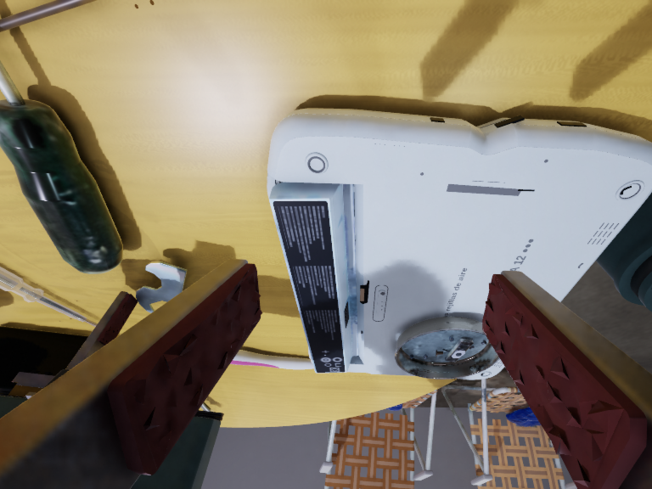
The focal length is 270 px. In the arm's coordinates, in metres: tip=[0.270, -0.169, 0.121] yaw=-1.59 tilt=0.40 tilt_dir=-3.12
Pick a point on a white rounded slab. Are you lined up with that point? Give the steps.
White rounded slab: at (438, 217)
Spot straight below the gripper: (373, 159)
Offset right in the picture ~ 0.039 m
Offset up in the picture ~ -0.033 m
Picture right, in the arm's axes = (cos(yaw), sin(yaw)) = (cos(-1.59), sin(-1.59)) = (-0.019, -1.000)
Picture up, in the arm's axes = (-sin(yaw), cos(yaw)) = (1.000, -0.019)
Move = offset right * picture right + offset up * picture up = 0.039 * (-0.019, -1.000) + (-0.033) * (1.000, -0.019) = (-0.034, -0.038) m
New position = tip + move = (0.270, -0.169) + (-0.034, -0.038) = (0.236, -0.207) m
Distance to move = sqrt((-0.034)**2 + (-0.038)**2) = 0.051 m
Lined up (within 0.02 m)? 0.051 >= 0.02, so no
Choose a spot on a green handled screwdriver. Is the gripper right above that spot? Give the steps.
Green handled screwdriver: at (51, 167)
Spot straight below the gripper: (373, 159)
Offset right in the picture ~ -0.174 m
Offset up in the picture ~ -0.011 m
Picture right, in the arm's axes = (cos(yaw), sin(yaw)) = (cos(-1.59), sin(-1.59)) = (-0.019, -1.000)
Picture up, in the arm's axes = (-sin(yaw), cos(yaw)) = (1.000, -0.019)
Move = offset right * picture right + offset up * picture up = -0.174 * (-0.019, -1.000) + (-0.011) * (1.000, -0.019) = (-0.008, 0.174) m
New position = tip + move = (0.270, -0.169) + (-0.008, 0.174) = (0.262, 0.005) m
Distance to move = sqrt((-0.008)**2 + 0.174**2) = 0.174 m
Lined up (within 0.02 m)? 0.174 >= 0.02, so no
